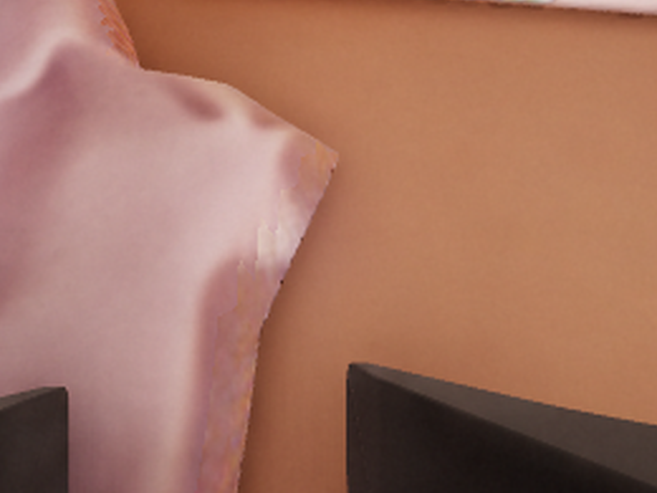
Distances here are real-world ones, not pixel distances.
straight-line distance the spot at (190, 243) to the spot at (142, 99) ... 3.5 centimetres.
distance camera to the spot at (142, 99) ... 10.7 centimetres.
camera depth of the spot at (246, 400) ... 9.3 centimetres.
